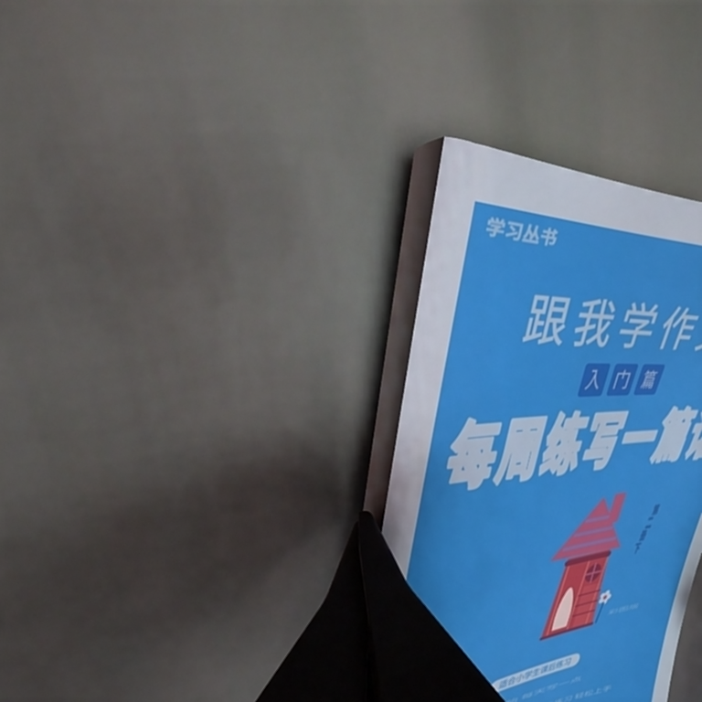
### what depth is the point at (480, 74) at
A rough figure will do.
around 10 cm

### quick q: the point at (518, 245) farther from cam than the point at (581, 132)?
no

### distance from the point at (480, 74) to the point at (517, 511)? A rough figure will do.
around 12 cm

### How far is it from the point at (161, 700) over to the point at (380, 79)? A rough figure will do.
around 18 cm

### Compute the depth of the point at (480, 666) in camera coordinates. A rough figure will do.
around 14 cm

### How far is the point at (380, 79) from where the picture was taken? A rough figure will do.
around 9 cm

